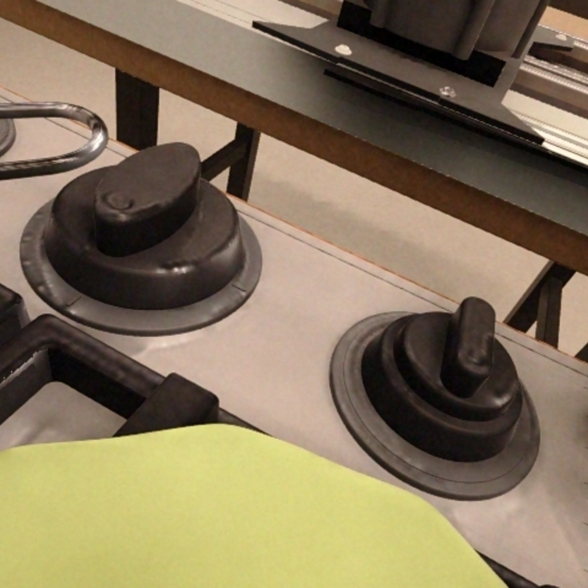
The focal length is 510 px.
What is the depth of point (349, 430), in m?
0.105
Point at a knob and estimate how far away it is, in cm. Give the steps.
Position in the image: (429, 387)
Opposite edges: (418, 313), (468, 462)
Span in the image = √((468 − 418)² + (462 − 313)²) = 157 px
True span ≈ 3.2 cm
Distance = focal length × true span ÷ span in the image = 510 × 3.2 ÷ 157 = 10.4 cm
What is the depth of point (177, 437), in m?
0.061
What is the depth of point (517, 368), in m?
0.130
